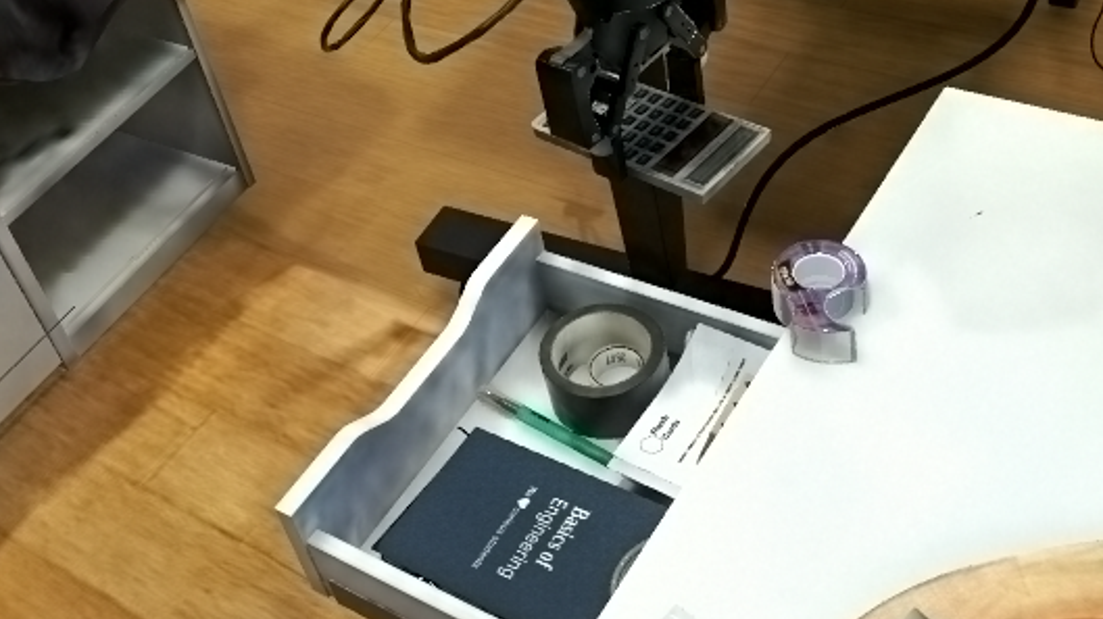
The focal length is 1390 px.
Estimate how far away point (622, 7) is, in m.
0.748
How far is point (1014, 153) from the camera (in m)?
0.865
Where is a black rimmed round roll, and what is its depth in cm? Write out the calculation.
Pixel: (580, 338)
Edges: (546, 386), (667, 356)
Span in the image = √((667 − 546)² + (386 − 356)²) = 125 px
True span ≈ 9.4 cm
Distance = focal length × true span ÷ span in the image = 1390 × 9.4 ÷ 125 = 104.5 cm
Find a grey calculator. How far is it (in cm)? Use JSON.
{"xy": [707, 153], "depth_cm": 81.9}
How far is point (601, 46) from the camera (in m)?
0.765
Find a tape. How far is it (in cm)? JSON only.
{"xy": [801, 271], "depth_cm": 80.1}
